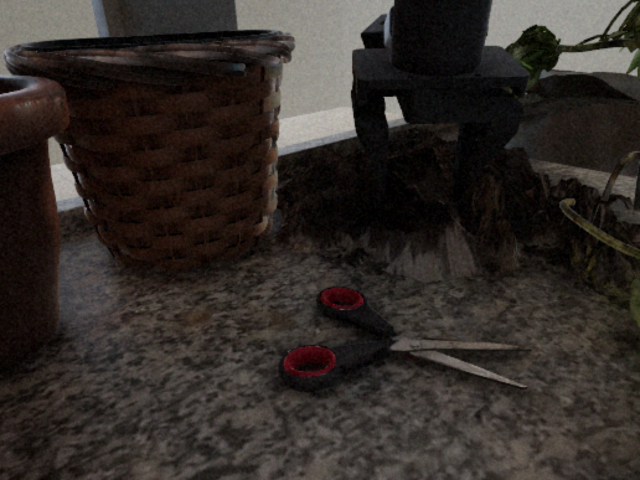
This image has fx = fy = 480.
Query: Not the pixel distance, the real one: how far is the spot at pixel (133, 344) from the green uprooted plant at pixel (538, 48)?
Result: about 379 mm
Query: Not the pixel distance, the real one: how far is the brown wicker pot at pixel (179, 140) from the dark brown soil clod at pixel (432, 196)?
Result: about 175 mm
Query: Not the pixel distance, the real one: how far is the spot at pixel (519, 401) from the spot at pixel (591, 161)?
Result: about 875 mm
